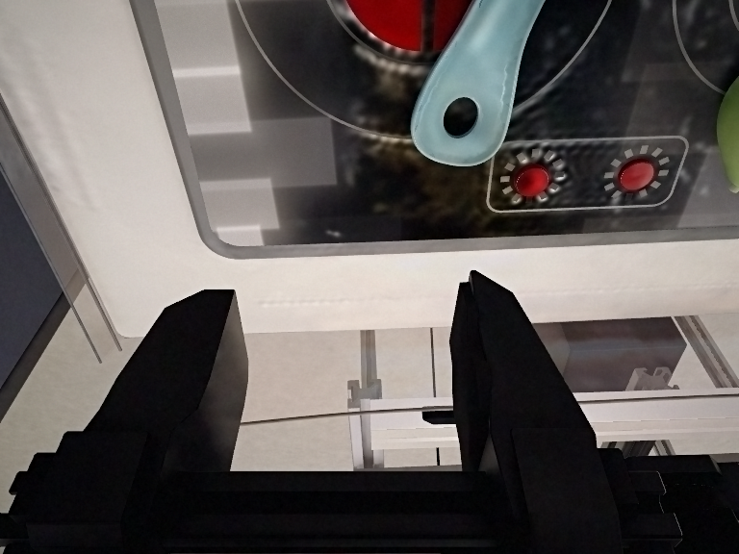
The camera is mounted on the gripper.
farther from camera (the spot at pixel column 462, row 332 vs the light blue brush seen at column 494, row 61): The light blue brush seen at column 494, row 61.
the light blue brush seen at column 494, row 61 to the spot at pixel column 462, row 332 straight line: 3.9 inches.
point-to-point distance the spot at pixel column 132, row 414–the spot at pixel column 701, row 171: 7.9 inches.
